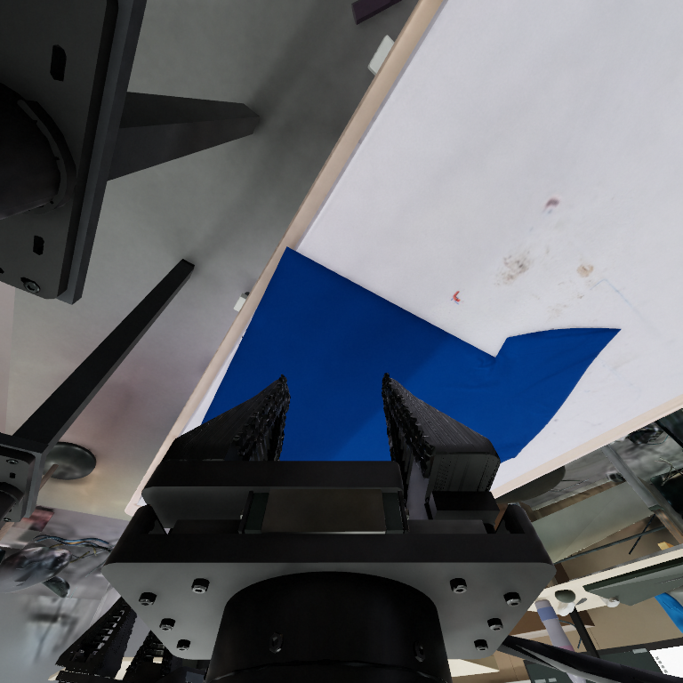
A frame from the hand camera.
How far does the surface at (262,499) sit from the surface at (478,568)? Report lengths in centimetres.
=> Approximately 5.2 centimetres
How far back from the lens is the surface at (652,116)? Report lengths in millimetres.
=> Approximately 195 millimetres
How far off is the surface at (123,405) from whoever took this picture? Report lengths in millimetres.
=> Approximately 1314 millimetres
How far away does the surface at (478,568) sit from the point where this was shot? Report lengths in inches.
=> Approximately 2.6 inches
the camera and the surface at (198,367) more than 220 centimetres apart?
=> No
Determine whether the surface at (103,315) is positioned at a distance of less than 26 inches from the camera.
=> No
